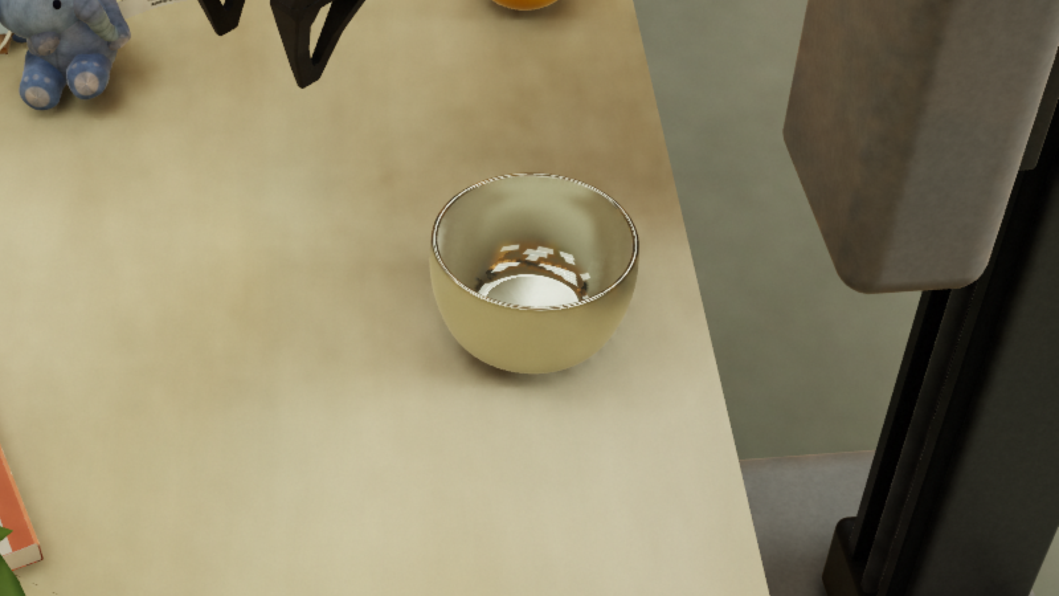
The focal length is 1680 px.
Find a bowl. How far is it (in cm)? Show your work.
Location: (565, 288)
Endpoints: (430, 272), (637, 272)
Size in the image = 637 - 430 = 207 px
Real size ~ 10.8 cm
Distance from the camera = focal length * real size / size in the image = 1680 * 10.8 / 207 = 87.7 cm
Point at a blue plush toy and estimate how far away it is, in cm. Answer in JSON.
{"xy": [77, 19], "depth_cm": 106.2}
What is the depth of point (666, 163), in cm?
103.9
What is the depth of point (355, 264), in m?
0.979
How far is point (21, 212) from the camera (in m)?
1.016
